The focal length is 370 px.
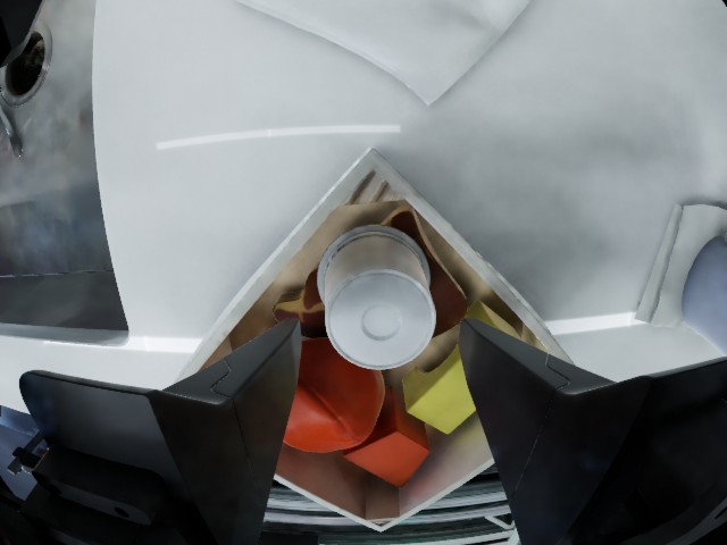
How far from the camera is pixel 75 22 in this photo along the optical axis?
256 millimetres

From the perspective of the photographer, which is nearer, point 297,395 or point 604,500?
point 604,500

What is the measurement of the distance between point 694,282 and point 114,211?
0.351 meters

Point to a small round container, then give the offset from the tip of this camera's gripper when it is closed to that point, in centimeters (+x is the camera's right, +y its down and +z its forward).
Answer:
(384, 291), offset (0.1, -1.4, 0.4)

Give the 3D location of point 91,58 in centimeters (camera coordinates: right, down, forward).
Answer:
(-29.6, -23.3, 27.2)

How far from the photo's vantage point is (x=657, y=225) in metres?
0.172

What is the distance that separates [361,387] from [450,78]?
14.4cm

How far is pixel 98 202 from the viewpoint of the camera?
32.3 centimetres

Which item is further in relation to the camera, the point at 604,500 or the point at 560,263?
the point at 560,263

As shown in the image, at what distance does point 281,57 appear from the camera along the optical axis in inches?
5.65

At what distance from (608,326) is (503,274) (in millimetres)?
89

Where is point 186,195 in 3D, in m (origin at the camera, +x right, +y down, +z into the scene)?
(-0.087, -0.038, 0.164)

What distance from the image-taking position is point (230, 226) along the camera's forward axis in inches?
6.68

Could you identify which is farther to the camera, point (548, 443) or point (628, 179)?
point (628, 179)

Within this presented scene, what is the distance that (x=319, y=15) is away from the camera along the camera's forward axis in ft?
0.439

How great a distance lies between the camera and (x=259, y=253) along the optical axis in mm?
175

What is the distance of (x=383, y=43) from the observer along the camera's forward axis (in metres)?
0.139

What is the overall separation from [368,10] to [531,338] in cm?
17.1
